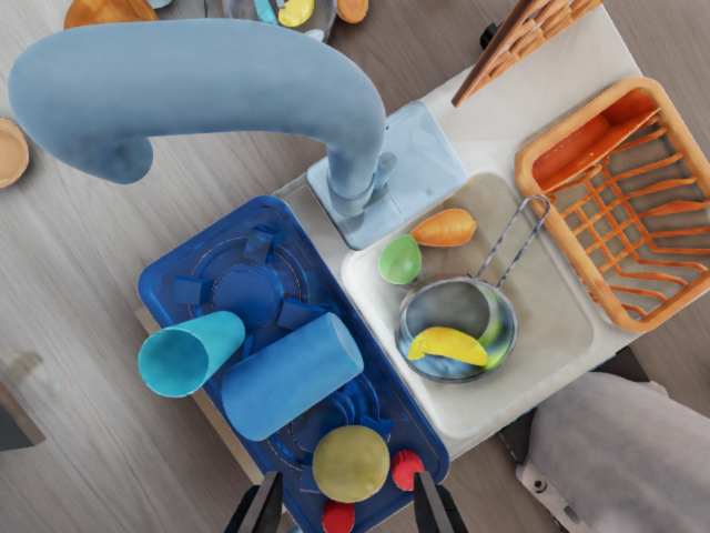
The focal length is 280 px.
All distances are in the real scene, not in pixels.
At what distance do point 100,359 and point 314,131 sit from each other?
38.2cm

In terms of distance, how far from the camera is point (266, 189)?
0.30 m

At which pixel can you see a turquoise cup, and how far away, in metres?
[201,354], 0.164 metres

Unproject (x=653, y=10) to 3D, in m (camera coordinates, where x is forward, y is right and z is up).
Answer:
(0.313, 0.335, 0.286)

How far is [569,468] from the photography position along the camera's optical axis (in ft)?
0.85

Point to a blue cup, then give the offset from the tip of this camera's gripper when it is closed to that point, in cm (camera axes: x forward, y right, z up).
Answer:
(288, 362), offset (1.2, -3.1, 5.8)

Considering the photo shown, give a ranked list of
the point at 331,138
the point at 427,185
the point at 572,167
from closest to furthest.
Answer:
1. the point at 331,138
2. the point at 427,185
3. the point at 572,167

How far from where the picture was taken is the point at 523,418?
11.97 inches

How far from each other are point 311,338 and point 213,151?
0.26 metres

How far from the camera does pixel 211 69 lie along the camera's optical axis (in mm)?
49

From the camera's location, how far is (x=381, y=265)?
0.24m

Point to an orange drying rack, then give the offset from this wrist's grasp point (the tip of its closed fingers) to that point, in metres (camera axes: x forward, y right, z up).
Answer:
[618,123], offset (0.088, 0.213, 0.222)

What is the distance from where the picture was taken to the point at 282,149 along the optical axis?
303mm

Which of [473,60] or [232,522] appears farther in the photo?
[473,60]

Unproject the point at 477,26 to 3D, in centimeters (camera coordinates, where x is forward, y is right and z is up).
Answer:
(30.6, 13.4, 26.3)

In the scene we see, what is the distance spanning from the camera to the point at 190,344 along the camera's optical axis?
160 mm

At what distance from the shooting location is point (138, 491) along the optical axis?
1.015 feet

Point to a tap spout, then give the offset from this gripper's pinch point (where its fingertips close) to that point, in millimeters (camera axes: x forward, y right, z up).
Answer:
[234, 76], offset (-84, -18, 142)

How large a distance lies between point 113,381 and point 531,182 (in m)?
0.44

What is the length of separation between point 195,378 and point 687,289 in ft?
1.09

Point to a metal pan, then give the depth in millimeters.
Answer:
[476,300], 248 millimeters

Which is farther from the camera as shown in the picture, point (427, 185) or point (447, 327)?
point (447, 327)

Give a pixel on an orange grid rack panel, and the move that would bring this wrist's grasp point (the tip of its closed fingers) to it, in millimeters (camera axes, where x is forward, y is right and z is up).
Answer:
[560, 18], offset (36, 129, 259)
